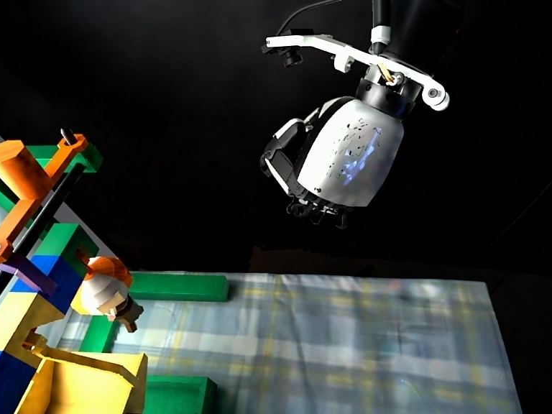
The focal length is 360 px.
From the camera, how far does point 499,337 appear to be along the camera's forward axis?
1.272 feet

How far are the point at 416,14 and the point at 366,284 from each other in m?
0.30

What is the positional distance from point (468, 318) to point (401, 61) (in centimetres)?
30.5

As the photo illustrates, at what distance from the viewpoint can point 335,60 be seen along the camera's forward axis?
31.5 cm

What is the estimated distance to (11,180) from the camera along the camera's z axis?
21.3cm

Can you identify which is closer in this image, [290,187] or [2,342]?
[2,342]

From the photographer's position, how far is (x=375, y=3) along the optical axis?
247 millimetres

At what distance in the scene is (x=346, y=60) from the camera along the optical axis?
0.31m

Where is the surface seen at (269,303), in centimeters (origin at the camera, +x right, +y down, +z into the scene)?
(-0.7, 11.9, 44.6)

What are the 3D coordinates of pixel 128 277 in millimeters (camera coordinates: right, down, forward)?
(-114, 55, 292)

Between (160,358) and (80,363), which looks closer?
(80,363)

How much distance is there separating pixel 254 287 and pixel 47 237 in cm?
25.9

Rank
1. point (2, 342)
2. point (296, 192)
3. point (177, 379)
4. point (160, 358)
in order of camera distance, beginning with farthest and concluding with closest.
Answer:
point (160, 358)
point (177, 379)
point (296, 192)
point (2, 342)

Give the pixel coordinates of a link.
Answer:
(33, 182)

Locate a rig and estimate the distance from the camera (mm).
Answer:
[145,285], 455 mm

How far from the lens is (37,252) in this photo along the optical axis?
0.793 ft

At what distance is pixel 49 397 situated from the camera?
0.29 m

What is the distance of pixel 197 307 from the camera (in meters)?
0.46

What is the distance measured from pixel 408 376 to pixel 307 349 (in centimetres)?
11.2

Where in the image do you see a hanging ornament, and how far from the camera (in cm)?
(111,281), 27.8 cm
